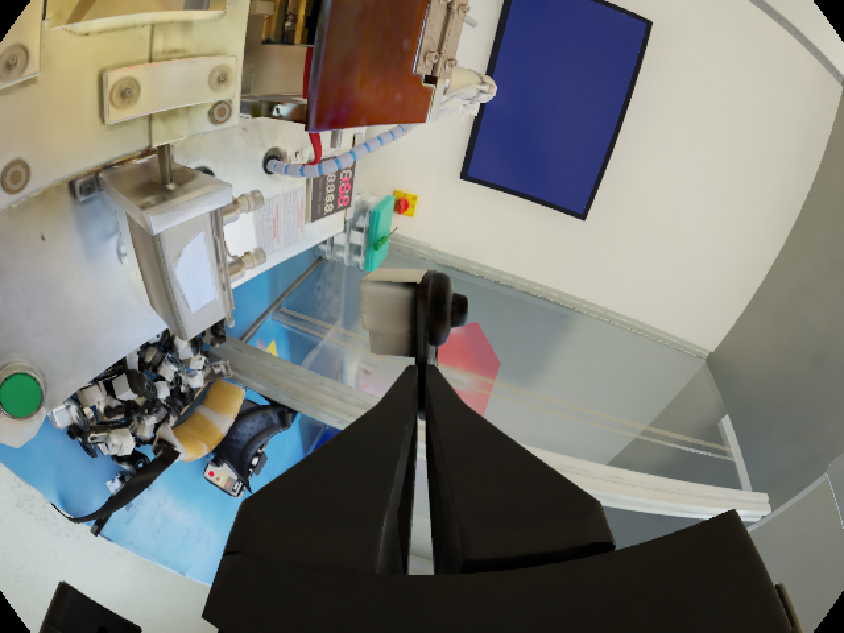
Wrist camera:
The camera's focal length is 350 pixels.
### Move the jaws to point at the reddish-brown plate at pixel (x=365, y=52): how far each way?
2.1 centimeters to the left; 11.0 centimeters up

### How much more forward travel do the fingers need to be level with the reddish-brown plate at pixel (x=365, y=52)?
5.4 centimeters

